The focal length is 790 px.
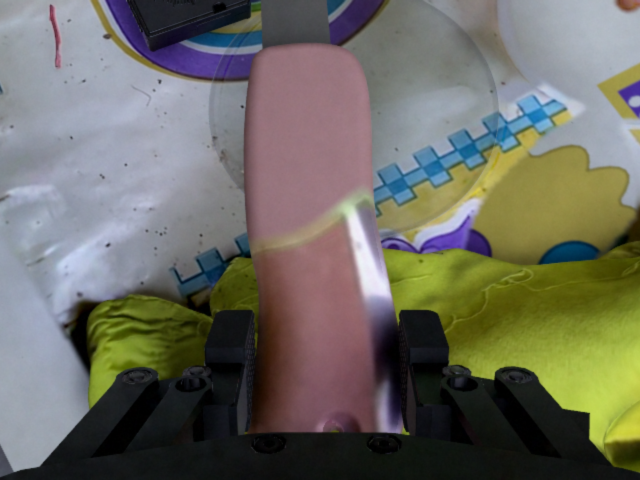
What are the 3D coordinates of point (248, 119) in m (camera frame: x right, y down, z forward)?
(-0.016, -0.027, 0.180)

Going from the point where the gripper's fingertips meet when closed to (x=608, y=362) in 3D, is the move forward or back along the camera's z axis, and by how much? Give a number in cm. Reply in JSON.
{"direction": "forward", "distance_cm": 7.7}

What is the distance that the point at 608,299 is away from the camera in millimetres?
252

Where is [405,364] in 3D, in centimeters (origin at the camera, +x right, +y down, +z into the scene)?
(1.6, 2.4, 15.0)

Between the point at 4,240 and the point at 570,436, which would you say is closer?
the point at 570,436

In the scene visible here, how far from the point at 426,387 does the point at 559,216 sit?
19.5cm

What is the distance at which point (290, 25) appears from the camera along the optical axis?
0.195 meters

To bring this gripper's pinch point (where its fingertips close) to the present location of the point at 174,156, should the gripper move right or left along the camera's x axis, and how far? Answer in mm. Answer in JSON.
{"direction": "left", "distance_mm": 61}

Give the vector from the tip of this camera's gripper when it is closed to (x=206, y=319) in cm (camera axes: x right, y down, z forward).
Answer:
(-4.2, 0.5, 12.2)

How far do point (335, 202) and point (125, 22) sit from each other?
8.33 inches

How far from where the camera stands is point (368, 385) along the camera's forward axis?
0.159 m

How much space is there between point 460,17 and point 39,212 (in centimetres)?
19.8

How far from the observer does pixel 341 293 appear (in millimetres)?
165

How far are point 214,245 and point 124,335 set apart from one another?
0.050 m

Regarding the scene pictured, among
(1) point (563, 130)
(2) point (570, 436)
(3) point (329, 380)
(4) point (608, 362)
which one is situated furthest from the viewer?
(1) point (563, 130)

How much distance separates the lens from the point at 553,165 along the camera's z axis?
0.322 metres

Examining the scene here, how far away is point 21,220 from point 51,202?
13 mm

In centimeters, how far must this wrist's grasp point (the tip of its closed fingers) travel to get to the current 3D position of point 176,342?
12.8

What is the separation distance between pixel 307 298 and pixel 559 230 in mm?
178

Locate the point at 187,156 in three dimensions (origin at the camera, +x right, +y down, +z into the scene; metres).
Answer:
(-0.055, -0.034, 0.325)

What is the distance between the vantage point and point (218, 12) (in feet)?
1.093

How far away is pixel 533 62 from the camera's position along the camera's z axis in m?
0.340

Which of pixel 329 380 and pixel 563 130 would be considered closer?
pixel 329 380

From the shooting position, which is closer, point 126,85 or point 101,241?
point 101,241

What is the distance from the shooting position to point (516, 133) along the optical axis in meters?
0.328

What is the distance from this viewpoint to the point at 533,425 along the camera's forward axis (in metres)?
0.123

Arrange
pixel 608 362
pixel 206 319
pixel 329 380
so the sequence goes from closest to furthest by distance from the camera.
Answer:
pixel 329 380, pixel 608 362, pixel 206 319
